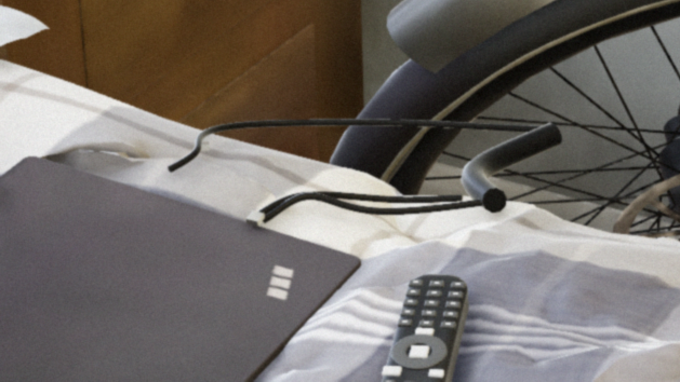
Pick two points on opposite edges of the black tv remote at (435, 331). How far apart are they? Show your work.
Actual size: about 3.6 cm
Edge pixels: (398, 323), (461, 338)
Size in the image = sqrt((461 - 398)^2 + (338 - 323)^2) = 65 px
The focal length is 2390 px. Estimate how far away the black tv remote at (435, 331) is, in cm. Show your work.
Depth = focal length * actual size / size in the image = 2390 * 3.6 / 65 = 132.4 cm
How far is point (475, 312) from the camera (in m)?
1.34
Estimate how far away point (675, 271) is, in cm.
136.3
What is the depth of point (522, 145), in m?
1.58
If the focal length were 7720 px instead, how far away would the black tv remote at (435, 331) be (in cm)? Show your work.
Depth = focal length * actual size / size in the image = 7720 * 3.6 / 65 = 427.6 cm
